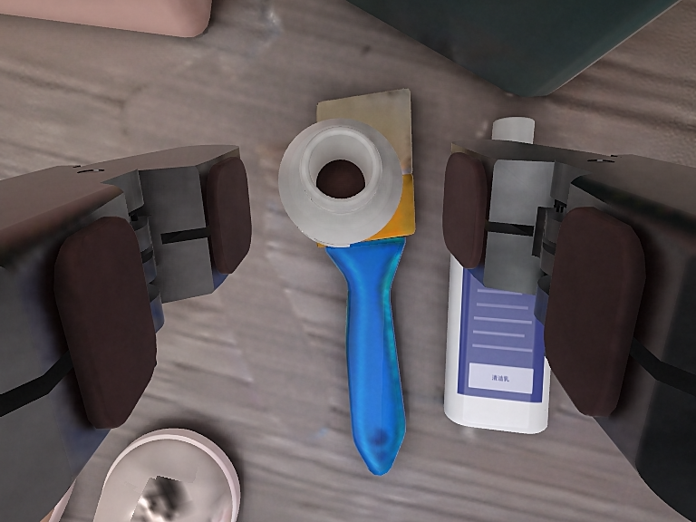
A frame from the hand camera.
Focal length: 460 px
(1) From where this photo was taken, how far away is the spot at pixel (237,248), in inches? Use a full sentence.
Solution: From the lens, the spot at pixel (237,248) is about 5.1 in away.
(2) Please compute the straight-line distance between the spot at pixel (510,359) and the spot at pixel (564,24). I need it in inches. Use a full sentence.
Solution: Measured point to point, the spot at pixel (510,359) and the spot at pixel (564,24) are 5.2 in apart.
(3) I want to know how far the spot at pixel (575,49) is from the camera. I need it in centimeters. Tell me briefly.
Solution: The spot at pixel (575,49) sits 16.7 cm from the camera.
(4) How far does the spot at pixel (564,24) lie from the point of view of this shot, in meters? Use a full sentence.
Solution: Measured from the camera, the spot at pixel (564,24) is 0.157 m away.
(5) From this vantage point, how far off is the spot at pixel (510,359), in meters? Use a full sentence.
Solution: From where the picture was taken, the spot at pixel (510,359) is about 0.202 m away.
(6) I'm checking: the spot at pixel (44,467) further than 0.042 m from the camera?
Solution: yes
